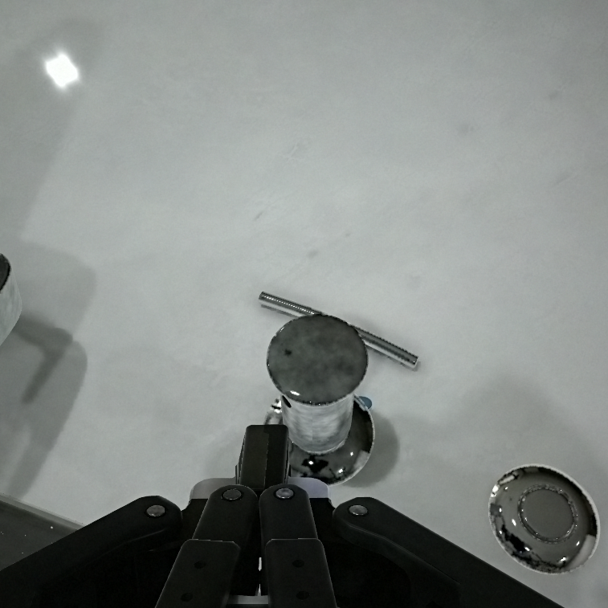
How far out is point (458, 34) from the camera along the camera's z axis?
47.1 cm

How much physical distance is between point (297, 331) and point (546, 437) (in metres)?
0.138

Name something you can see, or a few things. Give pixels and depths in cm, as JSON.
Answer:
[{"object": "round chrome disc", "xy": [545, 506], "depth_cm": 29.4}, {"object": "thin chrome rod", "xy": [373, 343], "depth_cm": 33.8}, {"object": "flanged chrome cylinder", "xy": [324, 364], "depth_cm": 25.2}]

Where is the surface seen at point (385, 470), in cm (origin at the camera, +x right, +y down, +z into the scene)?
(3.7, 7.5, 31.1)

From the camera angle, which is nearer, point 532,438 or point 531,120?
point 532,438

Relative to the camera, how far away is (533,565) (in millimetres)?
286

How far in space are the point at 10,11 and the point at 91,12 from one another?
0.190 ft

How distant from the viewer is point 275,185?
1.314ft

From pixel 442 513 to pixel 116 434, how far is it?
0.153 metres

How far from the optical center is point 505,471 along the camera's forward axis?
31.0 centimetres

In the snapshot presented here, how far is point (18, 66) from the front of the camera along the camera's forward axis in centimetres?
45.8

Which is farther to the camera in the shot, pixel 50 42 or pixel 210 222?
pixel 50 42

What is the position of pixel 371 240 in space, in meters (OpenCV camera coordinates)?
(0.037, -0.035, 0.379)

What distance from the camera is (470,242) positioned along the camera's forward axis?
378 millimetres

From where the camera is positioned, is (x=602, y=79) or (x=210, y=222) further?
(x=602, y=79)

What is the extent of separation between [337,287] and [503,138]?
0.150 meters

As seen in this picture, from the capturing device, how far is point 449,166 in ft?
1.337

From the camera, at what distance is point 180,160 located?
412mm
